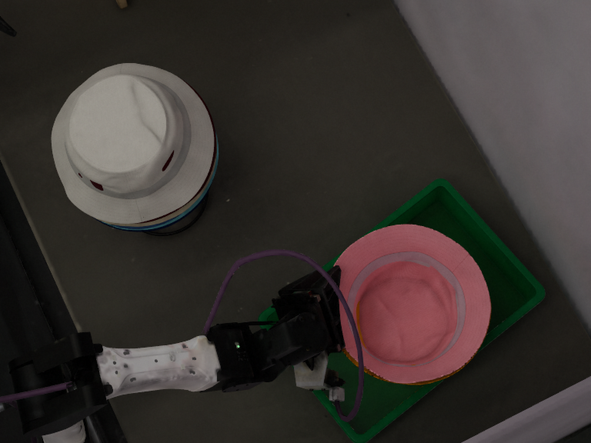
The real width of the white hat @ (101, 128) is about 0.8 ft.
The pink hat @ (372, 276) sits 6.0 ft from the camera.
Given the black wire hat stand @ (205, 203) and the white hat @ (101, 128), the farther one from the lens is the black wire hat stand.
